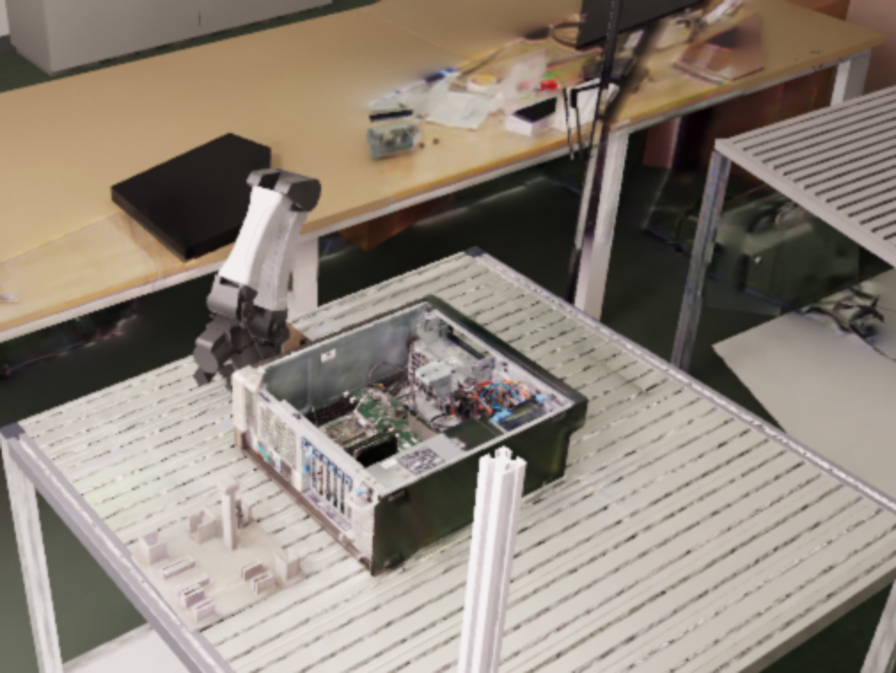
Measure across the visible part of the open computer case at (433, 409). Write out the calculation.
Real size ≈ 50.6 cm
Edges: (278, 487), (532, 360)
Size in pixels = √((532 - 278)² + (487 - 360)²) = 284 px
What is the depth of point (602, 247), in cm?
400.7
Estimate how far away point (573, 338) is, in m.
2.681
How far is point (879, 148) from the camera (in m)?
3.422
